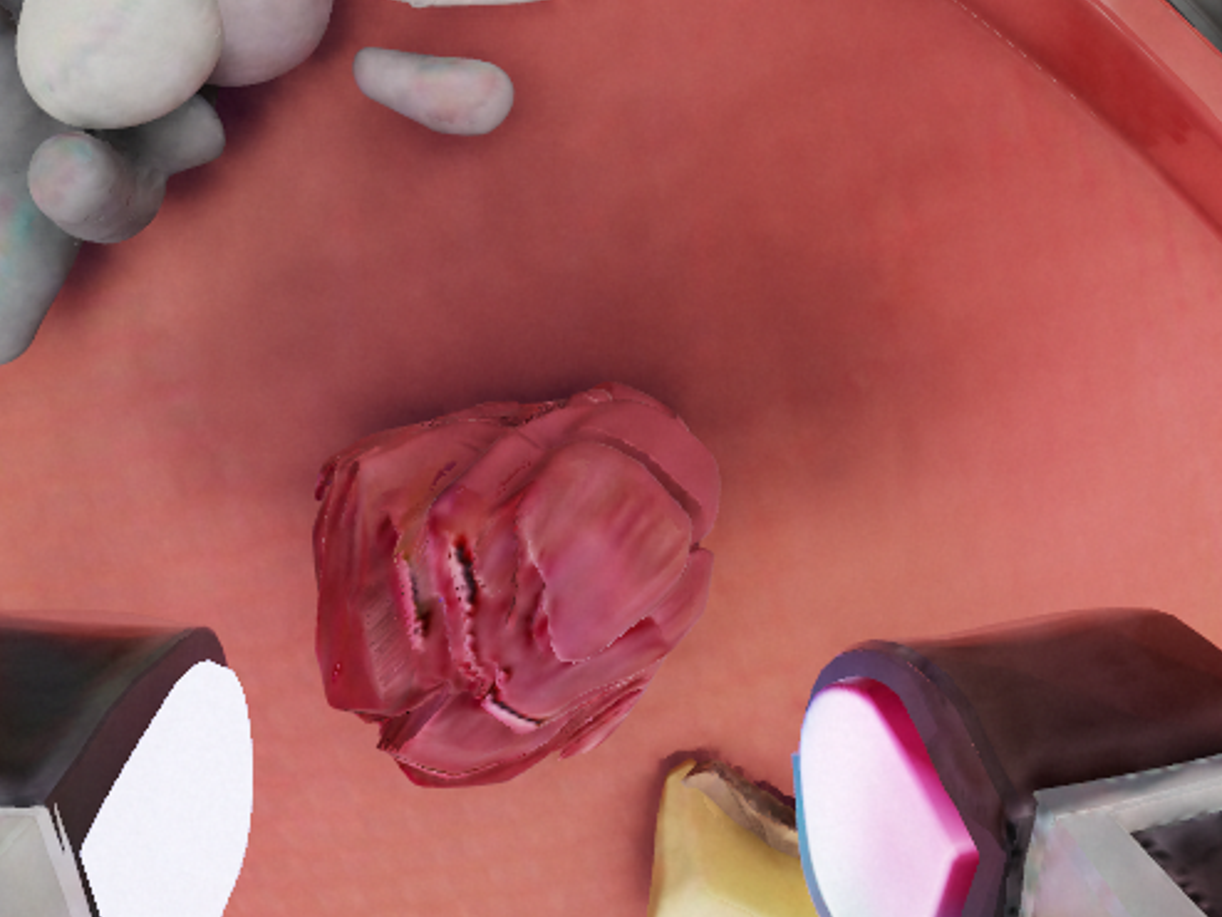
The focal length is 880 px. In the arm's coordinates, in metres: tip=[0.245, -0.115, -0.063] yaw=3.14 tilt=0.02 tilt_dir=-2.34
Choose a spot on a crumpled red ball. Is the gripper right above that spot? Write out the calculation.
Crumpled red ball: at (499, 531)
Where the gripper would land: (527, 648)
Gap right in the picture ~ -0.002 m
Gap up in the picture ~ 0.012 m
Picture right, in the arm's axes = (cos(yaw), sin(yaw)) = (cos(3.14), sin(3.14)) = (-1.000, 0.002)
Picture up, in the arm's axes = (-sin(yaw), cos(yaw)) = (-0.002, -1.000)
Move = gap right * picture right + gap up * picture up = -0.002 * (-1.000, 0.002) + 0.012 * (-0.002, -1.000) = (0.002, -0.012) m
Goal = tip + move = (0.245, -0.115) + (0.002, -0.012) = (0.247, -0.127) m
Length of the move = sqrt(0.002**2 + (-0.012)**2) = 0.012 m
Lined up (within 0.02 m)? 0.012 < 0.02, so yes
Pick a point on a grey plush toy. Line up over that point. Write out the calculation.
Grey plush toy: at (115, 8)
Where the gripper would land: (527, 648)
Gap right in the picture ~ -0.037 m
Gap up in the picture ~ 0.063 m
Picture right, in the arm's axes = (cos(yaw), sin(yaw)) = (cos(3.14), sin(3.14)) = (-1.000, 0.002)
Picture up, in the arm's axes = (-sin(yaw), cos(yaw)) = (-0.002, -1.000)
Move = gap right * picture right + gap up * picture up = -0.037 * (-1.000, 0.002) + 0.063 * (-0.002, -1.000) = (0.037, -0.063) m
Goal = tip + move = (0.245, -0.115) + (0.037, -0.063) = (0.282, -0.178) m
Length of the move = sqrt(0.037**2 + (-0.063)**2) = 0.073 m
Lined up already (within 0.02 m)? 0.073 >= 0.02, so no
